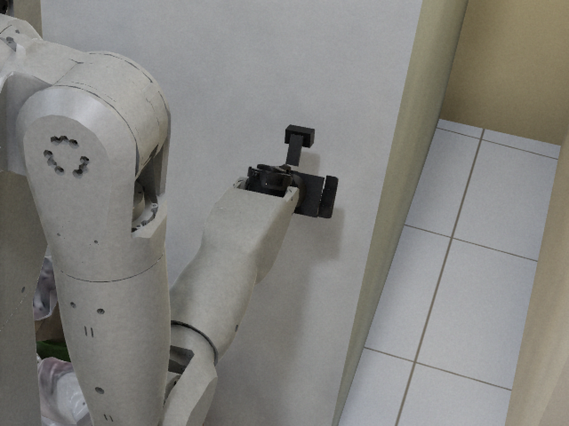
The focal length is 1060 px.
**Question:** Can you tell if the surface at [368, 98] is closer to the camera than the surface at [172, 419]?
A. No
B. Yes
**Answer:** A. No

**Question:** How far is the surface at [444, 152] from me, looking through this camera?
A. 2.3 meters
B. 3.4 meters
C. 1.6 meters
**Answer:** B. 3.4 meters

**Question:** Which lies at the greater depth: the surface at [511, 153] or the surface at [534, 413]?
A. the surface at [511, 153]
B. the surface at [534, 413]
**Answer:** A. the surface at [511, 153]

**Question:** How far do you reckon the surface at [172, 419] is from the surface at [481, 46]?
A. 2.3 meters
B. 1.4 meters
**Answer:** A. 2.3 meters

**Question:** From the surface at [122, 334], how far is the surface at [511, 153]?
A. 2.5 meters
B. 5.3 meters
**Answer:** A. 2.5 meters

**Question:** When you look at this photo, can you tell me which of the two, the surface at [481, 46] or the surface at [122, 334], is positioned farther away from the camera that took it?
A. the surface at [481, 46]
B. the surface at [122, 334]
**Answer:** A. the surface at [481, 46]

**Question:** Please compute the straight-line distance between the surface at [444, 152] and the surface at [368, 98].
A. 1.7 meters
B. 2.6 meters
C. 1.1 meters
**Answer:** A. 1.7 meters

